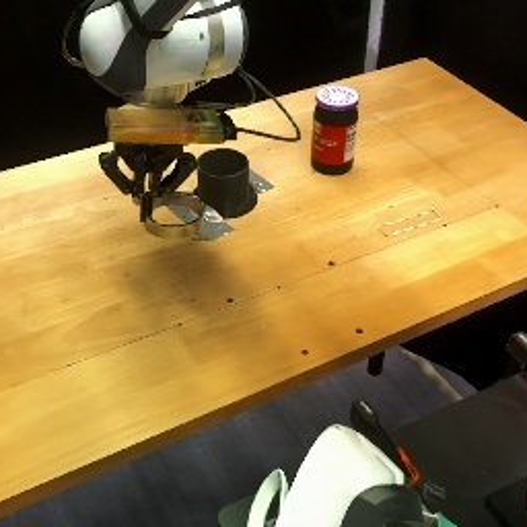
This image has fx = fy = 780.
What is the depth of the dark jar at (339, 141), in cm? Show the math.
Actual span ~ 7.1 cm
Edges: (310, 140), (356, 142)
Span in pixels = sqrt((356 - 310)**2 + (142 - 140)**2) = 46 px
Depth = focal length * actual span / span in pixels = 780 * 7.1 / 46 = 120.4 cm
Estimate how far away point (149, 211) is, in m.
1.040
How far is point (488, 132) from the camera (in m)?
1.373
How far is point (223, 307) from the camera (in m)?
1.029
